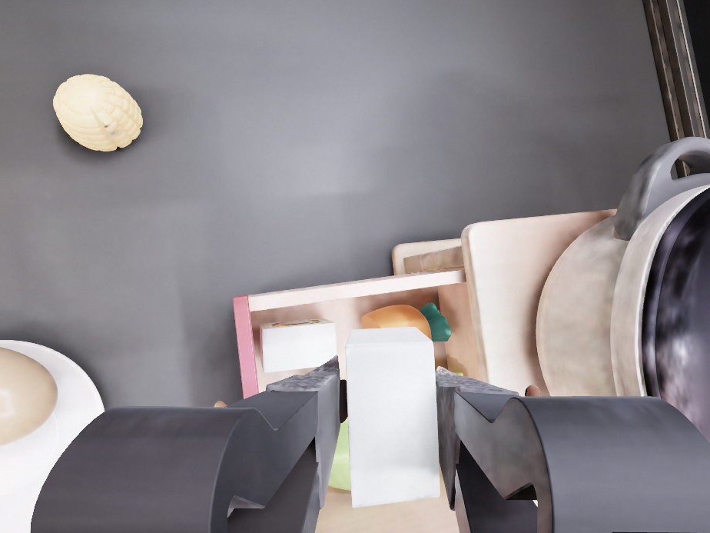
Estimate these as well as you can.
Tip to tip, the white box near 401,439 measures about 4 centimetres.
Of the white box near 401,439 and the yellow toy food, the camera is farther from the yellow toy food.
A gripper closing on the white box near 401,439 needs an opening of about 2 centimetres.
